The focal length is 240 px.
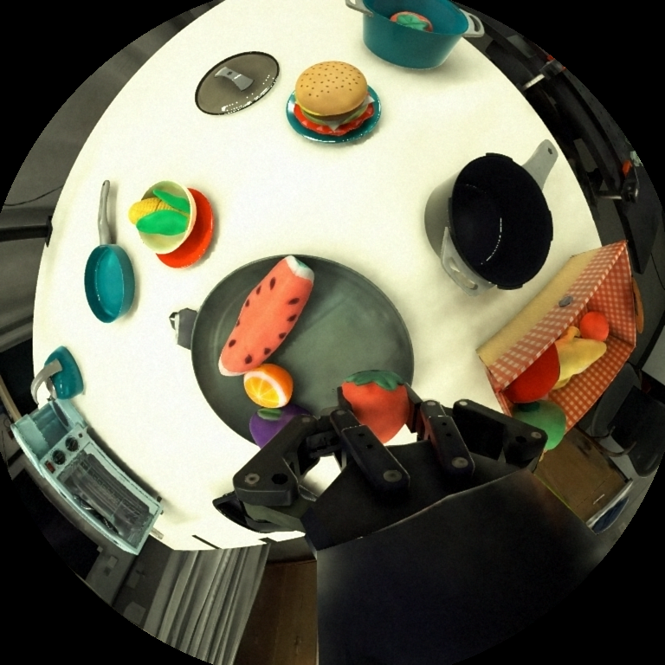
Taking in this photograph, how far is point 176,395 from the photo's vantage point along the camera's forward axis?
313 millimetres

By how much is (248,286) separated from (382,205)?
16.2cm

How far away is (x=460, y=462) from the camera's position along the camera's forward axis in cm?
6.7

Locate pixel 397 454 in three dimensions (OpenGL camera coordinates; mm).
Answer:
(26, -50, -89)

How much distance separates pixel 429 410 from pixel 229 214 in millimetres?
262

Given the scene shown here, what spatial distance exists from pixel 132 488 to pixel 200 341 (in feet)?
1.785

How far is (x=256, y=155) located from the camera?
0.206 m

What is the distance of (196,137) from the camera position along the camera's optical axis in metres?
0.193

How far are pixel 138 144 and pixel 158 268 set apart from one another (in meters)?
0.198

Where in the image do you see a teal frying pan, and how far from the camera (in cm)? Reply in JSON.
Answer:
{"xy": [115, 280], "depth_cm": 25.2}

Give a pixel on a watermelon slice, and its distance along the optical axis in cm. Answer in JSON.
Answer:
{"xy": [279, 294], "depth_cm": 19.7}

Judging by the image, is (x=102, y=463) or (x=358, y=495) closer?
(x=358, y=495)

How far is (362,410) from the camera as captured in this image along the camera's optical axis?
13.2 cm

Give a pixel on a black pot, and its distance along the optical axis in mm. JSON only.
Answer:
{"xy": [513, 233], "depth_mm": 199}

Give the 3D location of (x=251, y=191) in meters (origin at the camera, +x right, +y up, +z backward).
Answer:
(-0.086, 0.150, -0.220)

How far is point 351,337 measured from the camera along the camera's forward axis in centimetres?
26.4

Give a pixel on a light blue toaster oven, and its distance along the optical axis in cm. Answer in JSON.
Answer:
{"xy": [125, 503], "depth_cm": 33.5}

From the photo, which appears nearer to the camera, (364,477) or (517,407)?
(364,477)

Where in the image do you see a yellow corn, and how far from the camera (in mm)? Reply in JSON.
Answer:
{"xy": [164, 214], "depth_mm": 181}

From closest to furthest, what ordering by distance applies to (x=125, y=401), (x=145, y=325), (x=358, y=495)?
1. (x=358, y=495)
2. (x=145, y=325)
3. (x=125, y=401)

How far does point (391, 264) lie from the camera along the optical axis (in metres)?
0.242

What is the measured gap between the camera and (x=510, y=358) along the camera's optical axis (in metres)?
0.193
